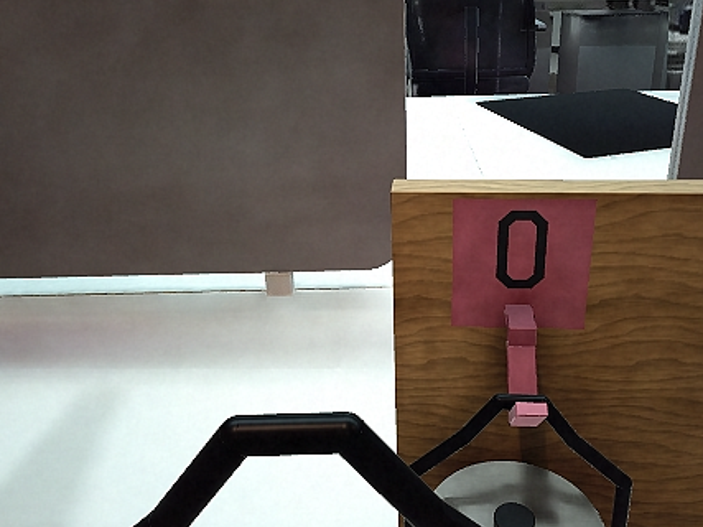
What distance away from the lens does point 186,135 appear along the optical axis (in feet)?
1.642

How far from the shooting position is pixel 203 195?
20.47 inches

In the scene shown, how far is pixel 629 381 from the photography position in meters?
0.215

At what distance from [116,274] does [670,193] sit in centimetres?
45.5

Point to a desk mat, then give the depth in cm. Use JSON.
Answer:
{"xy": [557, 119], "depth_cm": 100.3}

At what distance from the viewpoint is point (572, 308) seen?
0.207 metres

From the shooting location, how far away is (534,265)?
0.202m

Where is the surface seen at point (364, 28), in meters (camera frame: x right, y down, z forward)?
(0.009, -0.158, 0.462)

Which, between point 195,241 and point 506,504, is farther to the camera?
point 195,241

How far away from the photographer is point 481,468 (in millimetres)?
228

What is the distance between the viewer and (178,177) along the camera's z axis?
514 millimetres

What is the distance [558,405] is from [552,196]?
72 mm

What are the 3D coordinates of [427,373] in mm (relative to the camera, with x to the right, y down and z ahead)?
(24, 35, 223)

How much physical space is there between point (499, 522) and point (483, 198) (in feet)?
0.311

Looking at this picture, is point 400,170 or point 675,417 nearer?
point 675,417

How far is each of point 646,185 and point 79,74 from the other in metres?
0.412

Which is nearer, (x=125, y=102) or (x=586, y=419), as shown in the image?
(x=586, y=419)

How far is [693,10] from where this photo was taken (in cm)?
45.9
